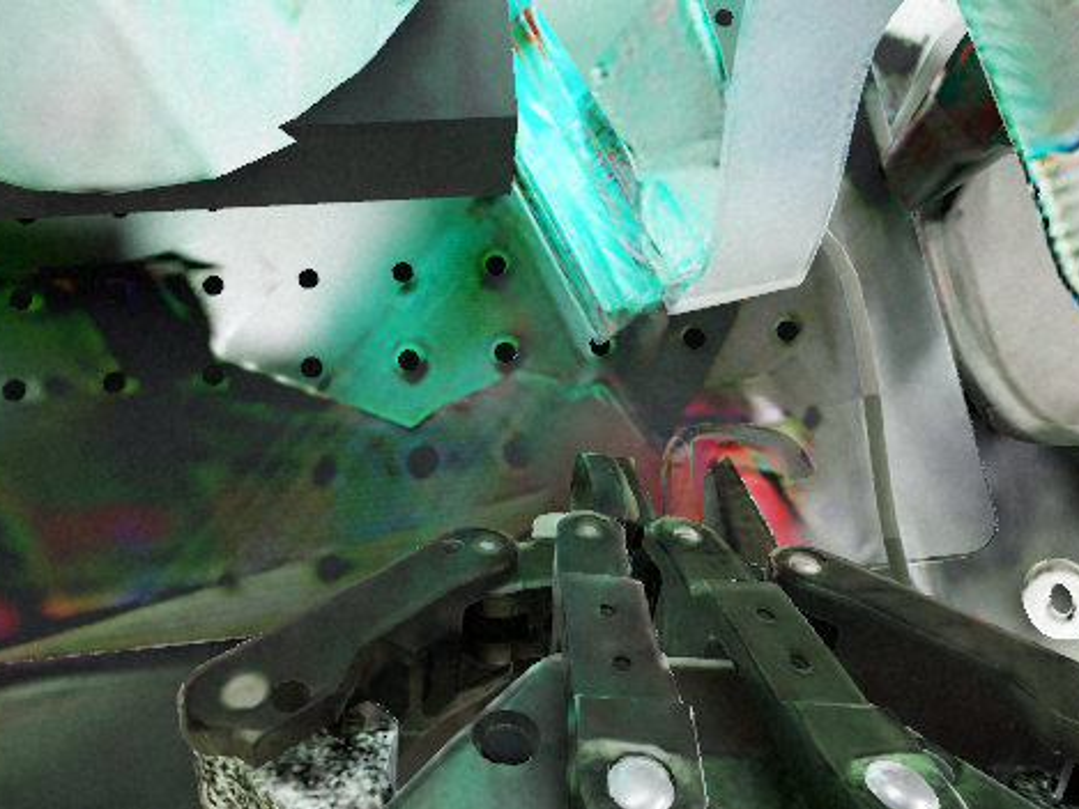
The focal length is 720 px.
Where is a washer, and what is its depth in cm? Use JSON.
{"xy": [1073, 626], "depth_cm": 18.5}
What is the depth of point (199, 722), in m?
0.082
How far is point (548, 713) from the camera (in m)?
0.087
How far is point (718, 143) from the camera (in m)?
0.169
